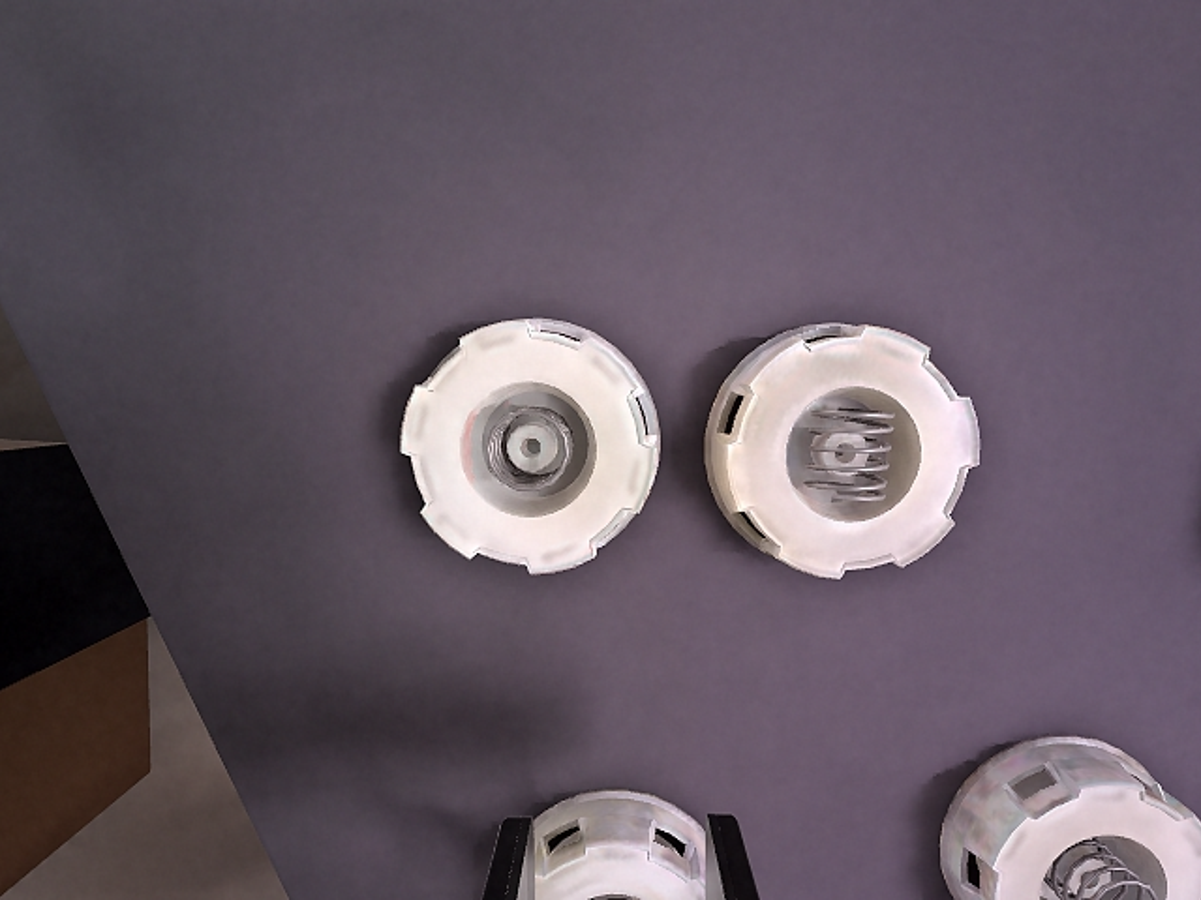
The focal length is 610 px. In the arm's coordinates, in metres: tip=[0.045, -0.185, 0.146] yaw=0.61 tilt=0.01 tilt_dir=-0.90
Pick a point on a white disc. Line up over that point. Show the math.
White disc: pixel (590, 370)
Where the gripper would land: (618, 729)
Error right in the picture: about -0.008 m
Error up in the picture: about 0.101 m
Picture right, in the arm's axes = (cos(yaw), sin(yaw)) = (cos(0.61), sin(0.61)) = (0.820, 0.573)
Picture up, in the arm's axes = (-sin(yaw), cos(yaw)) = (-0.573, 0.820)
Move = error right * picture right + error up * picture up = -0.008 * (0.820, 0.573) + 0.101 * (-0.573, 0.820) = (-0.064, 0.078) m
New position = tip + move = (0.045, -0.185) + (-0.064, 0.078) = (-0.019, -0.107) m
Distance to move = sqrt((-0.064)^2 + 0.078^2) = 0.101 m
Lined up to begin with (within 0.02 m)? 0.101 >= 0.02, so no
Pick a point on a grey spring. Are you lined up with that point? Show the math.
Grey spring: pixel (1121, 882)
Where the gripper would land: (618, 729)
Error right in the picture: about 0.123 m
Error up in the picture: about -0.025 m
Picture right, in the arm's axes = (cos(yaw), sin(yaw)) = (cos(0.61), sin(0.61)) = (0.820, 0.573)
Picture up, in the arm's axes = (-sin(yaw), cos(yaw)) = (-0.573, 0.820)
Move = error right * picture right + error up * picture up = 0.123 * (0.820, 0.573) + (-0.025) * (-0.573, 0.820) = (0.115, 0.050) m
New position = tip + move = (0.045, -0.185) + (0.115, 0.050) = (0.160, -0.135) m
Distance to move = sqrt(0.115^2 + 0.050^2) = 0.125 m
Lined up (within 0.02 m)? 0.125 >= 0.02, so no
